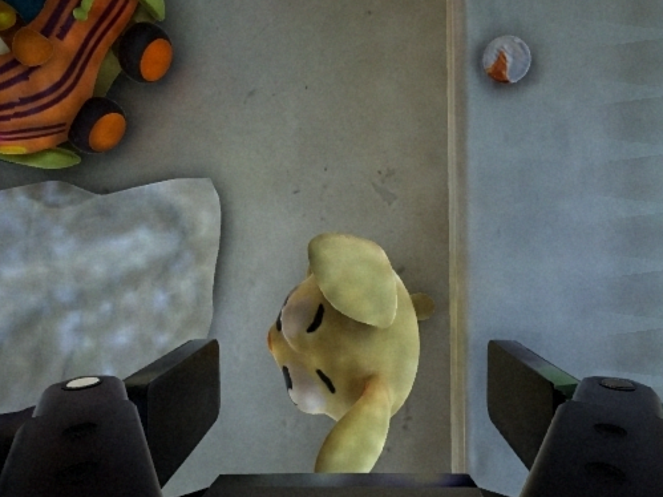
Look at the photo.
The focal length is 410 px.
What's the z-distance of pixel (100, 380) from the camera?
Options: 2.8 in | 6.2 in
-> 2.8 in
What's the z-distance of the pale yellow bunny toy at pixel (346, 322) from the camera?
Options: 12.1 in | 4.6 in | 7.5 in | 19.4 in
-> 4.6 in
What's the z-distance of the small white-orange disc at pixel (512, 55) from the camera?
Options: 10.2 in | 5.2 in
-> 5.2 in
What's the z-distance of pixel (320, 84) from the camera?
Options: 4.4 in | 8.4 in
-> 8.4 in
